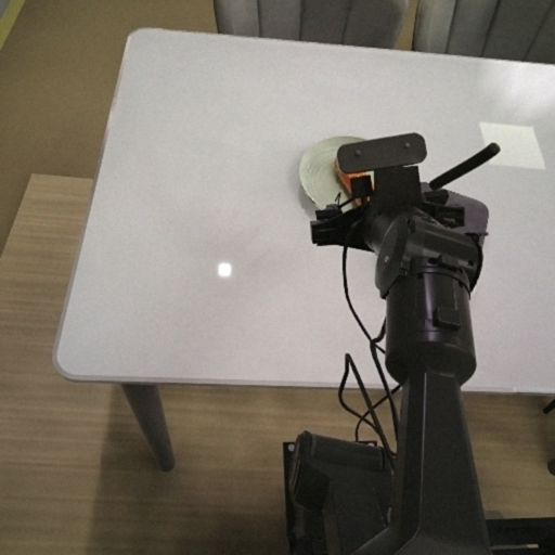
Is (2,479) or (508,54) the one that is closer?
(2,479)

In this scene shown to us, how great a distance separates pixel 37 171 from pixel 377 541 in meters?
1.845

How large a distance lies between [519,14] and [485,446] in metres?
1.176

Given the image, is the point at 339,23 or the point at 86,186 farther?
the point at 86,186

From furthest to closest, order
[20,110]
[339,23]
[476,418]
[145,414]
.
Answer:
[20,110], [476,418], [339,23], [145,414]

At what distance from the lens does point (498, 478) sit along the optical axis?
1385 mm

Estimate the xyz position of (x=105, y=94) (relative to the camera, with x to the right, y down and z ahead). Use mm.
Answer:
(-687, -731, 2019)

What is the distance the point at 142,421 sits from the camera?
1.016m

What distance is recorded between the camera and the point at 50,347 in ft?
4.748

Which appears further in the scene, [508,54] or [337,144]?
[508,54]

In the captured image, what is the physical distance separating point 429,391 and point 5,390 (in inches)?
54.25

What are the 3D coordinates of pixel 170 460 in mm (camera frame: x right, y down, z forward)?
(-266, 455, 1257)

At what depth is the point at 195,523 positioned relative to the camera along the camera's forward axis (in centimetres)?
125.4

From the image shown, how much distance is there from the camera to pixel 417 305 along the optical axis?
328 millimetres

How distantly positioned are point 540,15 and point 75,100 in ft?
5.335

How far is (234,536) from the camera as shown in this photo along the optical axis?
1.248 metres

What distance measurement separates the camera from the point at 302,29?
1.336 meters

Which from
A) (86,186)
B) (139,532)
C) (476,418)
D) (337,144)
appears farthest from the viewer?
(86,186)

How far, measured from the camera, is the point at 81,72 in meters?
2.073

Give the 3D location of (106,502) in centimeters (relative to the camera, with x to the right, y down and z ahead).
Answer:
(-42.6, 56.1, 125.8)

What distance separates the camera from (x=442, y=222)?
0.522m

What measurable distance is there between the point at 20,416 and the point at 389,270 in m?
1.296

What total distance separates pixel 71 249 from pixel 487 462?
1.402 m
